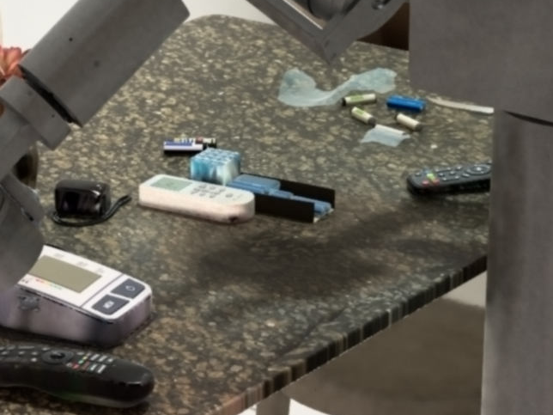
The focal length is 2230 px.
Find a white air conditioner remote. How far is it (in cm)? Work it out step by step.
Pixel: (221, 209)
Edge pixels: (139, 187), (253, 210)
Apparent size = sqrt((253 - 139)^2 + (210 - 187)^2) = 116 px
True size: about 12.9 cm
Distance = focal length * true size / apparent size = 2230 * 12.9 / 116 = 248.0 cm
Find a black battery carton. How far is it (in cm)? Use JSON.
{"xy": [286, 210], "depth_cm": 232.6}
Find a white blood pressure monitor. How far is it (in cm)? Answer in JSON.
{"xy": [88, 308], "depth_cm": 205.5}
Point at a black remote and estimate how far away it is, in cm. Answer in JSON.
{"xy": [107, 387], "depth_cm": 192.2}
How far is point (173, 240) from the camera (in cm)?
228.7
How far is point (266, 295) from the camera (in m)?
2.148
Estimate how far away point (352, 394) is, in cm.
272.3
